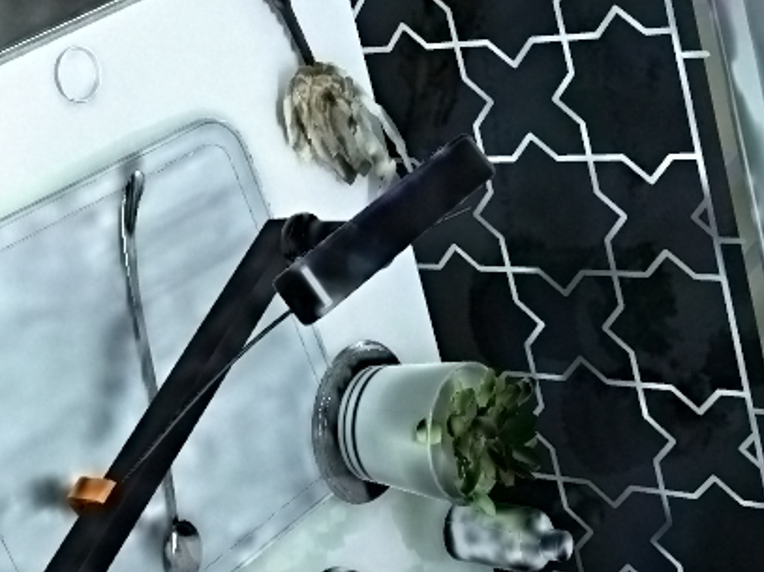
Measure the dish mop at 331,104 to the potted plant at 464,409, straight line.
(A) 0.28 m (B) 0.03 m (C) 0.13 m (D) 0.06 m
A
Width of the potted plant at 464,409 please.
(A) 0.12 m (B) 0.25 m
A
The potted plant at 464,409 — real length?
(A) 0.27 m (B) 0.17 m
B
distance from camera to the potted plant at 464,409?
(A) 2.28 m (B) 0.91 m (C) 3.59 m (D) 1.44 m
D
